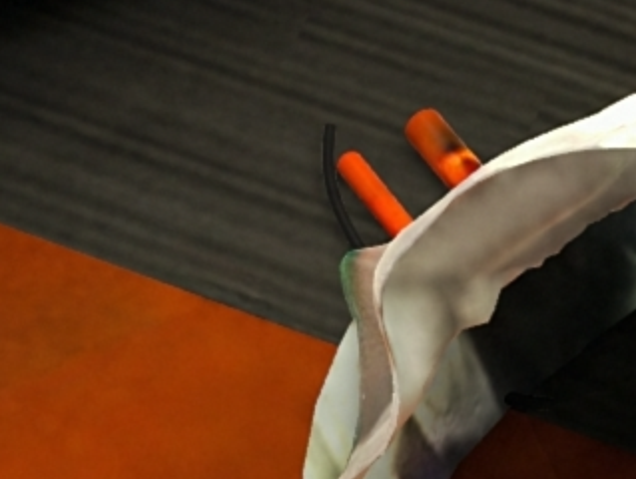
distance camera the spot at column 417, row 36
Maybe 4.1 feet.
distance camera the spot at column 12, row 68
Maybe 4.1 feet.
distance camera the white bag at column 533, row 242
Maybe 3.1 feet.
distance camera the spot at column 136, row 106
Maybe 4.0 feet.
